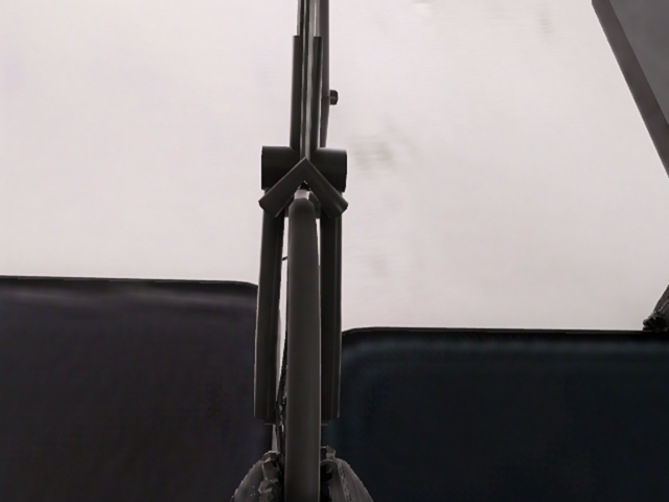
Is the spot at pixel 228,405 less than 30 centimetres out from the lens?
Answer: Yes.
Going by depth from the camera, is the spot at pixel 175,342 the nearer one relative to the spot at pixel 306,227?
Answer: No.
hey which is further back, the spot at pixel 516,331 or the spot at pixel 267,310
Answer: Probably the spot at pixel 516,331.
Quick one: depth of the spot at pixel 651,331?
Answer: Around 15.3 centimetres.
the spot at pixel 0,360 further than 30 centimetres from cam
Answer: No.
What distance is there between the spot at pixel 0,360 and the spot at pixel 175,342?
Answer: 3.5 centimetres or so.
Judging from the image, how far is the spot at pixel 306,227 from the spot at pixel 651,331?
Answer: 9.7 centimetres
